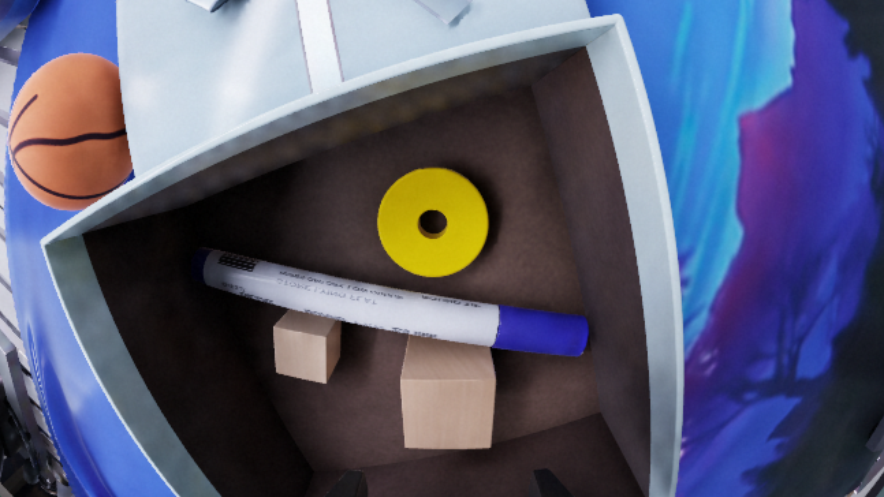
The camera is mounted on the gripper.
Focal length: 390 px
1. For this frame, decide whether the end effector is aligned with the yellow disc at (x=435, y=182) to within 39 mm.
nope
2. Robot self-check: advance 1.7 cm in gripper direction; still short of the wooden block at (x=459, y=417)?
yep
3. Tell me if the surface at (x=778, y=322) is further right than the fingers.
yep
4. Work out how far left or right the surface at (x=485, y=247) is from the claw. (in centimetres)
The off-center distance of the surface at (x=485, y=247) from the gripper centerline is 1.3 cm right.
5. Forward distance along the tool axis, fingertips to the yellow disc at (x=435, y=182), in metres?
Ignoring sideways offset, the yellow disc at (x=435, y=182) is ahead of the fingertips along the gripper's pointing direction by 0.056 m.
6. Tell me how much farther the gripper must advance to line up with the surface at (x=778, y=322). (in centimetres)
Ignoring sideways offset, the surface at (x=778, y=322) is ahead of the fingertips along the gripper's pointing direction by 6.1 cm.
